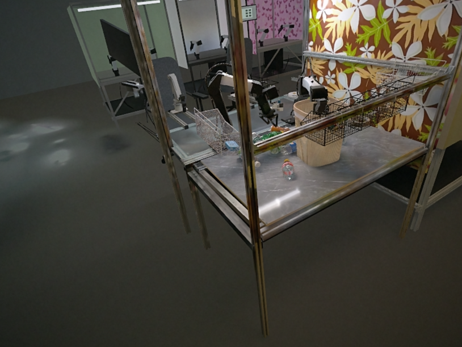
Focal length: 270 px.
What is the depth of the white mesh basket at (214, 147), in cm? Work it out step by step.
True size ≈ 28.6 cm
Opposite edges: (194, 107), (238, 155)
Size in pixels = √((238 − 194)² + (155 − 107)²) = 65 px
Depth = focal length × true size ÷ size in pixels = 270 × 28.6 ÷ 65 = 118.8 cm
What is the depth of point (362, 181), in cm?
133.4
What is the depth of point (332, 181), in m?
1.334
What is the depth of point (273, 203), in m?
1.242
